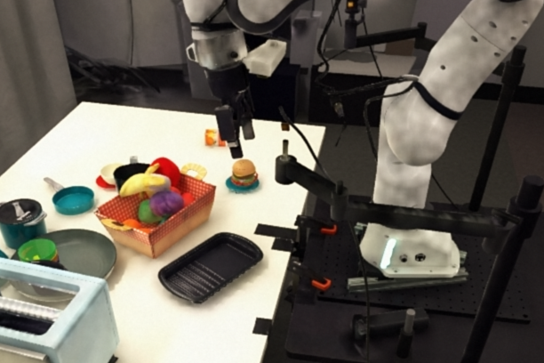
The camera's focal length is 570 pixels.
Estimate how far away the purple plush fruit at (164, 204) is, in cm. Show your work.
Actual size ≈ 8.7 cm
Edges: (149, 204), (184, 204)
Size in the image = 184 − 149 = 35 px
Depth = focal length × actual size / size in the image = 570 × 8.7 / 35 = 141.7 cm
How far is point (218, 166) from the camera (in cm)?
177.1
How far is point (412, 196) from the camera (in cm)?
117.0
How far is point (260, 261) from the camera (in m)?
1.416
